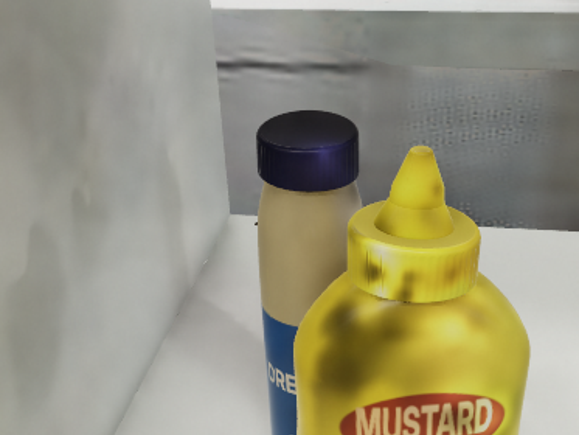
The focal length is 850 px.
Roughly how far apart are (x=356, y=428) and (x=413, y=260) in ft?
0.20

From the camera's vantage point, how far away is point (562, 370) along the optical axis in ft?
1.41

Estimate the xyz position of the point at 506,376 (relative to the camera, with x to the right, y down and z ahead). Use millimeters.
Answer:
(68, 50, 260)

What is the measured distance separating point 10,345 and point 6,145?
0.07m

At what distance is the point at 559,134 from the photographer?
72.5 centimetres

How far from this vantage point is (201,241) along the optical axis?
1.758 ft

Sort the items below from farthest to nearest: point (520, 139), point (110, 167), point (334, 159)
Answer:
point (520, 139), point (110, 167), point (334, 159)

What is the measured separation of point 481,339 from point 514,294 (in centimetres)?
25.4

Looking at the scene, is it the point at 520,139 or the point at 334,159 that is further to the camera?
the point at 520,139

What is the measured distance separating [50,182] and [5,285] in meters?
0.05

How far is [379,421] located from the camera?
0.26 meters

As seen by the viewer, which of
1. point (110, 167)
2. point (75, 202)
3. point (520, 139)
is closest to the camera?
point (75, 202)

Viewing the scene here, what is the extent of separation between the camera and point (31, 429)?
1.084 ft

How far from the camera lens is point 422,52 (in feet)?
2.37

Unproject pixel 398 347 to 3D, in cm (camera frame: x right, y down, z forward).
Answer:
(3.3, 3.9, 25.1)

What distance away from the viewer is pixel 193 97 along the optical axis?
506mm

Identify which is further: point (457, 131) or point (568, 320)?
point (457, 131)

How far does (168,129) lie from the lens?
18.35 inches

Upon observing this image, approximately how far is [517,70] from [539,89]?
0.03m

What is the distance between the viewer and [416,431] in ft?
0.86

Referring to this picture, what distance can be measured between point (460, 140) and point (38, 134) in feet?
1.61

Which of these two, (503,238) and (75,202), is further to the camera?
(503,238)

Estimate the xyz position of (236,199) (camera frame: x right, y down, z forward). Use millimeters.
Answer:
(-50, -17, 822)
